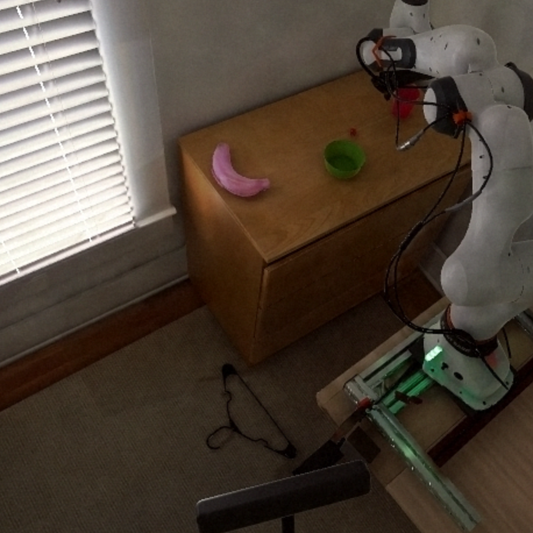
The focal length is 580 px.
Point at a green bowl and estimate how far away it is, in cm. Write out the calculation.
Location: (347, 163)
Endpoints: (324, 158), (365, 158)
Size in pixels = 365 − 324 = 41 px
True size ≈ 11.8 cm
Depth = focal length × true size ÷ size in pixels = 580 × 11.8 ÷ 41 = 166.9 cm
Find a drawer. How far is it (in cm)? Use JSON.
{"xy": [283, 313], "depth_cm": 184.4}
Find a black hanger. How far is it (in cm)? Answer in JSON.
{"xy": [290, 447], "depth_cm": 200.5}
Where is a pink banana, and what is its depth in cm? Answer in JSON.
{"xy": [253, 186], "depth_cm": 154.8}
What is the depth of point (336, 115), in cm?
180.3
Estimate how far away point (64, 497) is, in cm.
182.0
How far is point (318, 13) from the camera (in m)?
1.599
